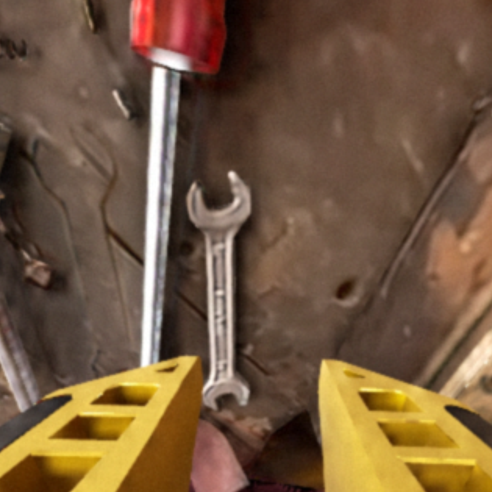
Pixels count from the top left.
Query: gripper to the steel open end spanner at (230,221): go left or go right? Tell me briefly.
Result: Left, judging by the image.
Query: How big is the sideways gap from the hand to pixel (152,338), and which way? Measure in m. Tell me briefly.
Result: 0.044 m to the left, more or less.
Query: aligned with pixel (352,103) within 0.05 m? Write 1 for yes and 0 for no.
Result: 0
Query: Compute the distance along the gripper's forward axis from the finger tips to the steel open end spanner at (230,221). Measure in m. Tell me briefly.
Result: Roughly 0.037 m.
Query: Camera distance of pixel (352,103)? Measure in m. Tell me briefly.
Result: 0.098 m or so.
Query: How far is pixel (152,338) from where the picture was taken? Measure in m. Tell me briefly.
Result: Approximately 0.121 m.
